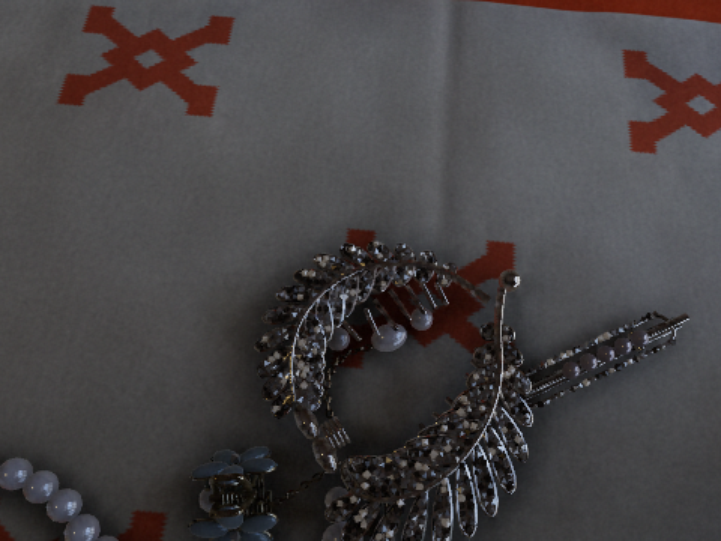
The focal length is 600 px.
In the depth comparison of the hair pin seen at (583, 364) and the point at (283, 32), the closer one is the hair pin seen at (583, 364).
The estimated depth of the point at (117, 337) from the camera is 164 mm.
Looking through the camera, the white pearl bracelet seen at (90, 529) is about 141 mm away.
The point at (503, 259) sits 167 mm from the camera.
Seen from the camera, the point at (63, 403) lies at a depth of 158 mm.
